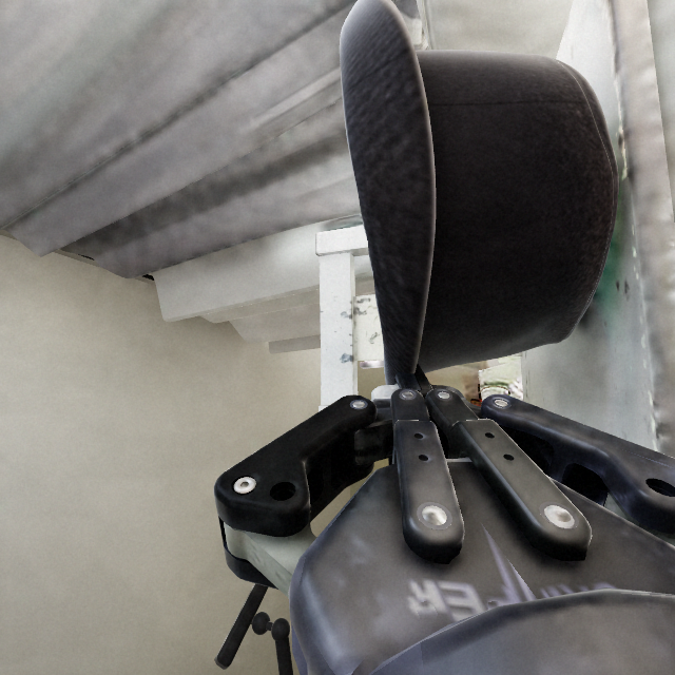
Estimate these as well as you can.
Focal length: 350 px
[INFO] farther object (the black hat at (534,161) | the spot at pixel (614,482)): the black hat at (534,161)
[INFO] the spot at pixel (553,520) compared to the spot at pixel (401,26), nearer: the spot at pixel (553,520)
[INFO] Distance (the spot at pixel (401,26), the black hat at (534,161)): 61 millimeters
[INFO] the spot at pixel (566,230) depth estimate: 132 millimeters
[INFO] the spot at pixel (498,159) distance to camera: 118 millimeters
